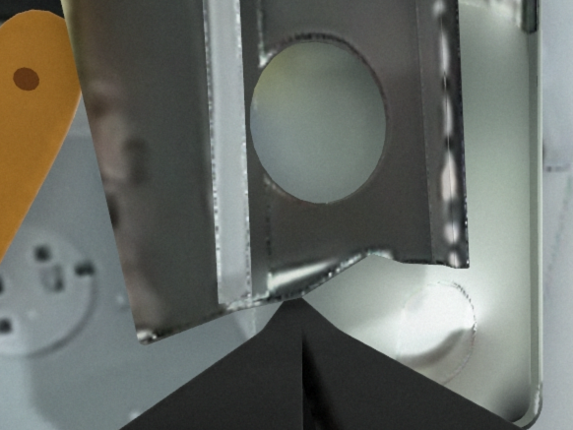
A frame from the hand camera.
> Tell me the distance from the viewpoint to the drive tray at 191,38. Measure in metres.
Roughly 0.078 m.
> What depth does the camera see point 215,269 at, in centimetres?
Roughly 8.5 cm.
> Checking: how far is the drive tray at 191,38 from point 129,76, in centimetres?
Roughly 1.5 cm.
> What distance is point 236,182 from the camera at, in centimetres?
Roughly 7.8 cm.
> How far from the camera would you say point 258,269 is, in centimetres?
Roughly 8.9 cm.
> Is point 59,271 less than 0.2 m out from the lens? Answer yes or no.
Yes.
